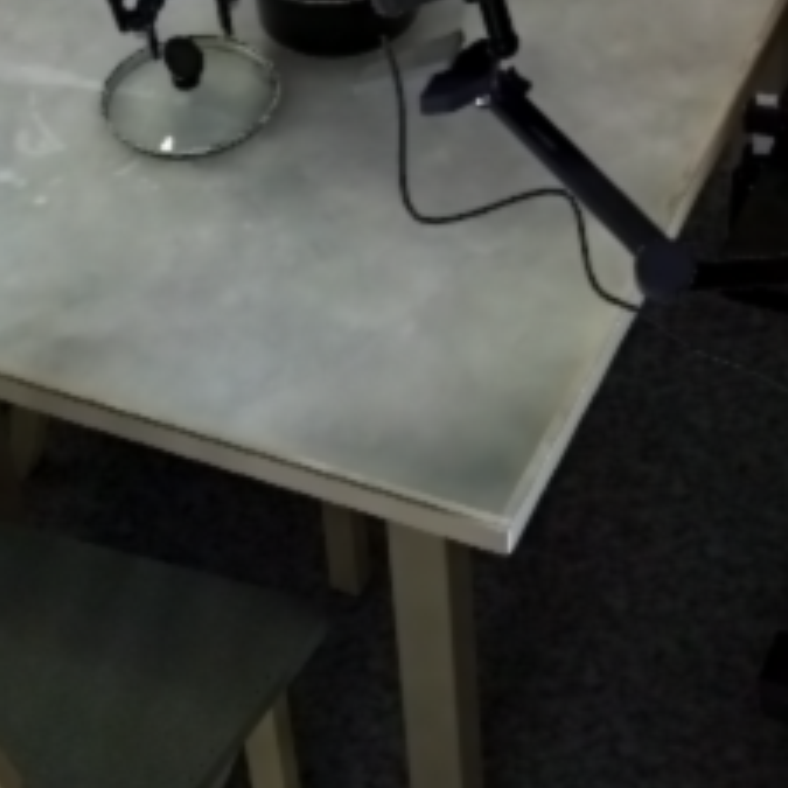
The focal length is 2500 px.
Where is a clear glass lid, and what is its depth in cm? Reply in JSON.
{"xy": [222, 106], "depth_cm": 232.7}
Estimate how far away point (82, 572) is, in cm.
237.2
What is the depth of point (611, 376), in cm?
305.0
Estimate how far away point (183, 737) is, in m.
2.222
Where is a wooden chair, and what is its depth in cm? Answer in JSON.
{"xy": [12, 754], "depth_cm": 223.9}
